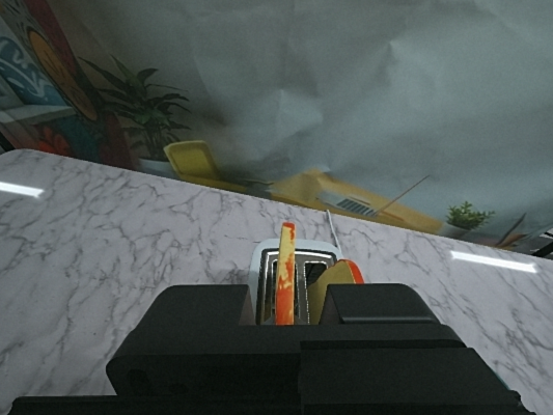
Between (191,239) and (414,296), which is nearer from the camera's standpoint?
(414,296)

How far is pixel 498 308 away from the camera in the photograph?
449 mm

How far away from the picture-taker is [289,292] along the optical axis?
125 millimetres

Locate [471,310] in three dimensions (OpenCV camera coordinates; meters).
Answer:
(0.412, 0.219, 0.440)

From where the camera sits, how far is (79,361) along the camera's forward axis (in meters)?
0.331

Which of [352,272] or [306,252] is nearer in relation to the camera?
[352,272]

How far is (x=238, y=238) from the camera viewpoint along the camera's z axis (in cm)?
50.6

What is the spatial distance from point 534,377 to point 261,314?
1.728 ft

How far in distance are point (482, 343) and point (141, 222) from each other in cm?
74.6

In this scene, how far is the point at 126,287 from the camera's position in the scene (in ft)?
1.340

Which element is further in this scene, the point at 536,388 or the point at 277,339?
the point at 536,388

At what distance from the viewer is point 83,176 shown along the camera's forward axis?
0.588m

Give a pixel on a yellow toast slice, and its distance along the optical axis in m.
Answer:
(288, 268), 0.134 m

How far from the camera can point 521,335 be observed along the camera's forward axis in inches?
16.32

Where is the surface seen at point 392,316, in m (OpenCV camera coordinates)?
(0.022, 0.021, 0.040)

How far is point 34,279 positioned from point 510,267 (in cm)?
103.5

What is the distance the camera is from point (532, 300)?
1.541 ft

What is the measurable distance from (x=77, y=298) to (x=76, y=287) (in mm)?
22
